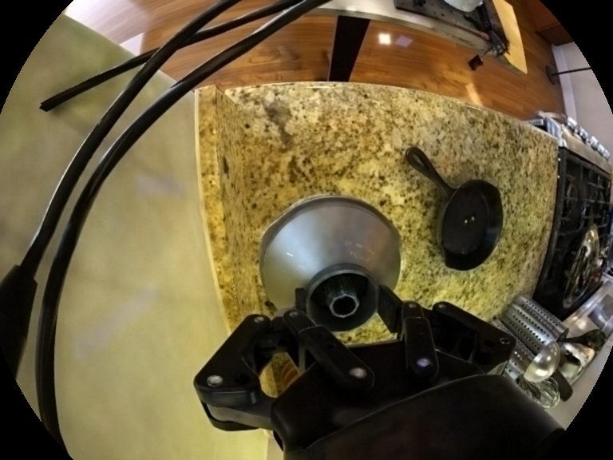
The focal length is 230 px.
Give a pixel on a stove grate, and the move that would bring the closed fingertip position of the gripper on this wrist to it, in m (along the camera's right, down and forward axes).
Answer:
(547,267), offset (0.647, 0.055, 0.196)

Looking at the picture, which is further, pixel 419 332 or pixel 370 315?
pixel 370 315

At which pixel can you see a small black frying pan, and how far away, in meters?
(468,230), 0.331 meters

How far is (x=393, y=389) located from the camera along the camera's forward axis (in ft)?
0.20

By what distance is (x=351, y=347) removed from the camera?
0.09m

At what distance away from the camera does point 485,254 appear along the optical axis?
12.66 inches

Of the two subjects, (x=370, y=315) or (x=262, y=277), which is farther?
(x=262, y=277)

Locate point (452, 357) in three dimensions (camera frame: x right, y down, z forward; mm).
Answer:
(61, 53, 70)

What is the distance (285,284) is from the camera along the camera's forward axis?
0.17 metres

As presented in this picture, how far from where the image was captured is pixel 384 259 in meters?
0.17

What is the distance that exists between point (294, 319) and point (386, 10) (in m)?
0.53

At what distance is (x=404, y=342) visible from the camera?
0.09 meters

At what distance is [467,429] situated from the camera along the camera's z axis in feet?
0.07

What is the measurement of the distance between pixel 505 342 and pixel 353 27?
75.6cm

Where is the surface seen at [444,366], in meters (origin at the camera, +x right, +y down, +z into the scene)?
(0.054, 0.054, 0.065)

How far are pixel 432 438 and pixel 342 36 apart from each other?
31.77 inches

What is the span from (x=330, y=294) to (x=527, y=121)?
755mm

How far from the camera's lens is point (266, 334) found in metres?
0.10

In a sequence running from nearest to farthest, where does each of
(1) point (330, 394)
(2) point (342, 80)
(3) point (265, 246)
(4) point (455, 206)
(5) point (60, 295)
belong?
(5) point (60, 295) → (1) point (330, 394) → (3) point (265, 246) → (4) point (455, 206) → (2) point (342, 80)
